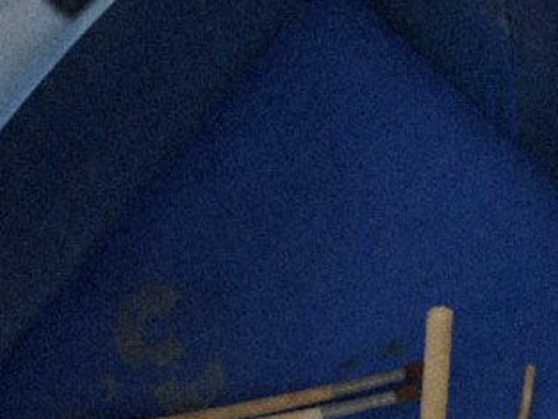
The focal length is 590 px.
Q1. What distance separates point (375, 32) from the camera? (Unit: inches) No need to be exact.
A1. 8 inches.

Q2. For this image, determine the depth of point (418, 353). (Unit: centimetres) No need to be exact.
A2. I'd say 20 centimetres.

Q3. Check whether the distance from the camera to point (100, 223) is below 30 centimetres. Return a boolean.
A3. true

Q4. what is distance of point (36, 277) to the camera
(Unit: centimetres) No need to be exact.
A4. Depth: 15 centimetres.

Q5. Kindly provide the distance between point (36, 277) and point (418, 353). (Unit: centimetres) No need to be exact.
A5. Approximately 13 centimetres.

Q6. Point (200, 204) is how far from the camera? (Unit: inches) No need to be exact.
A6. Point (200, 204) sits about 8 inches away.

